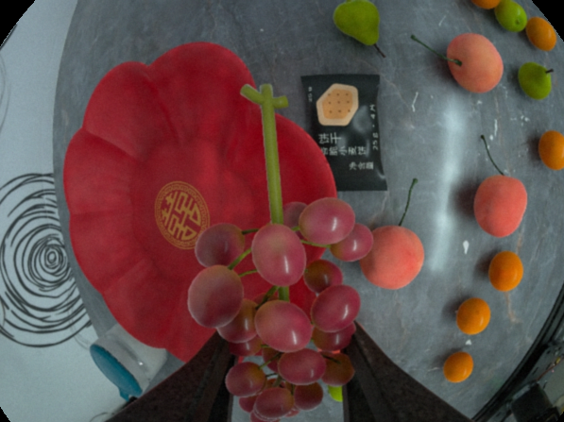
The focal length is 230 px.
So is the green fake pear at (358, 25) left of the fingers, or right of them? right
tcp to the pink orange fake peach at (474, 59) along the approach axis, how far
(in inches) around 2.1in
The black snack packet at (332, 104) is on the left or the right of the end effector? right
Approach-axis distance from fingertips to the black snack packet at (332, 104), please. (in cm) around 8.7cm
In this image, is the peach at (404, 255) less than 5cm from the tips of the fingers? no
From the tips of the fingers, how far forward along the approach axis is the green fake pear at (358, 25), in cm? around 8.2cm
